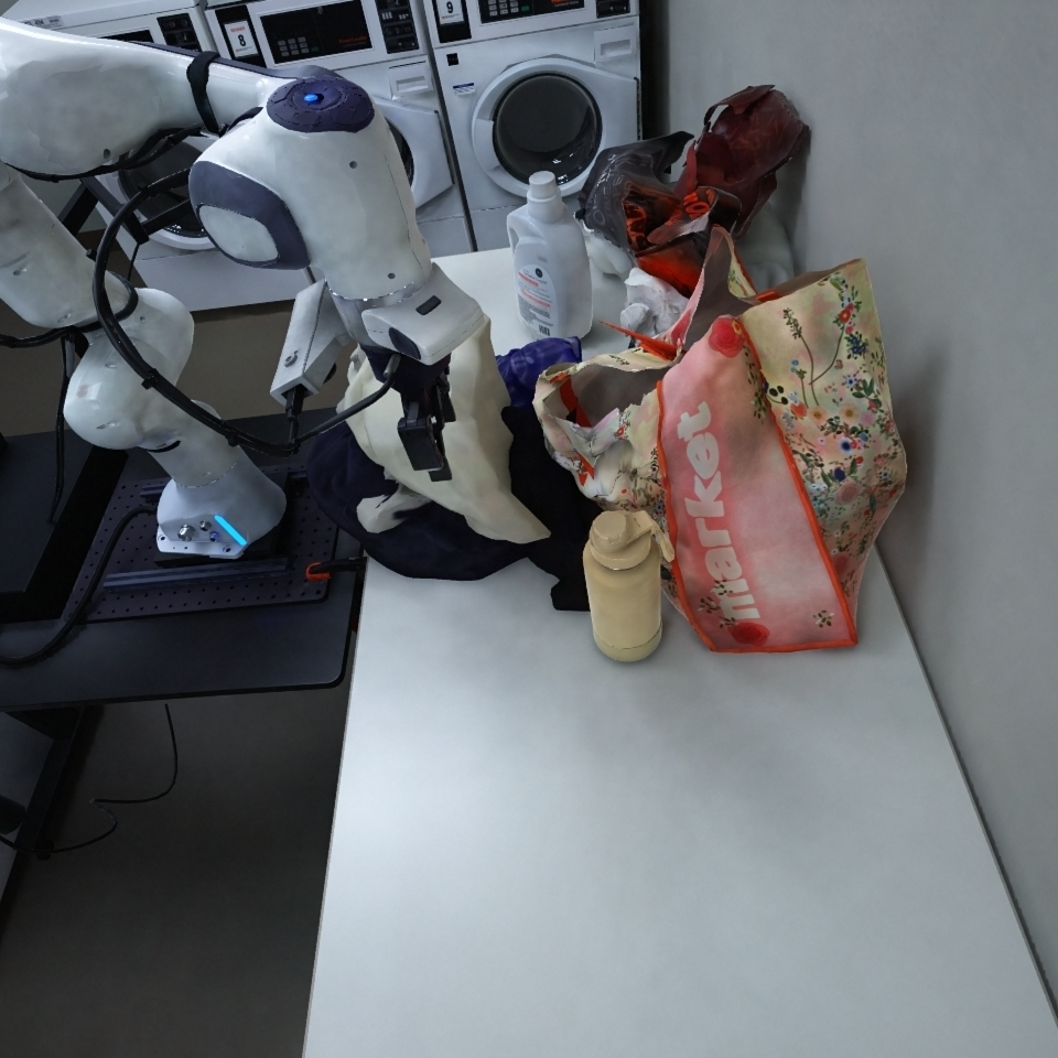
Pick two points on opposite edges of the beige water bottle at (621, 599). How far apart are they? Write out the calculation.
Actual size ≈ 8.8 cm
Edges: (588, 601), (660, 597)
Size in the image = sqrt((660 - 588)^2 + (601 - 597)^2) = 72 px
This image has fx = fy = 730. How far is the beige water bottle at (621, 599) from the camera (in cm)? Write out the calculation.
Distance from the camera = focal length * actual size / size in the image = 730 * 8.8 / 72 = 89.2 cm
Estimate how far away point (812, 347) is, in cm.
79.0
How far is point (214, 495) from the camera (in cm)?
113.9
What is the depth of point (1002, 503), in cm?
72.5
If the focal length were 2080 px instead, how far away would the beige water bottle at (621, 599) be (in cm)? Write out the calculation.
Distance from the camera = focal length * actual size / size in the image = 2080 * 8.8 / 72 = 254.2 cm
